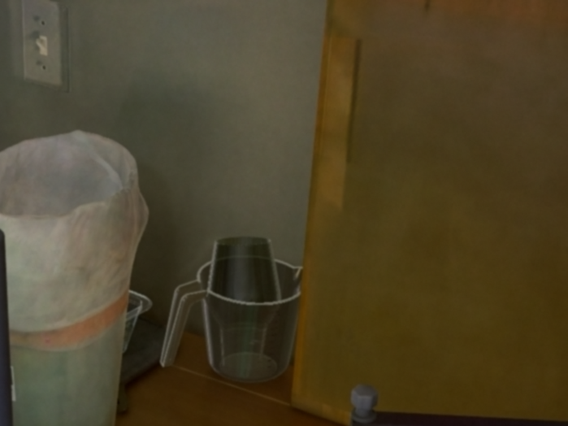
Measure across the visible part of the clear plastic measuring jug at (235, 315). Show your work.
Real span ≈ 15.3 cm
Edges: (172, 303), (295, 328)
Span in the image = √((295 - 172)² + (328 - 303)²) = 126 px
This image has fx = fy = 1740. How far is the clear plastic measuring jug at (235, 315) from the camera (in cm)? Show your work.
Distance = focal length · real span / span in the image = 1740 · 15.3 / 126 = 211.3 cm
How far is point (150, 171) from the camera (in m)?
2.22
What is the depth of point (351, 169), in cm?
193.5
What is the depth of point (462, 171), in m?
1.86
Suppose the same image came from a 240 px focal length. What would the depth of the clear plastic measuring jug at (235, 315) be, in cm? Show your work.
Distance = focal length · real span / span in the image = 240 · 15.3 / 126 = 29.1 cm
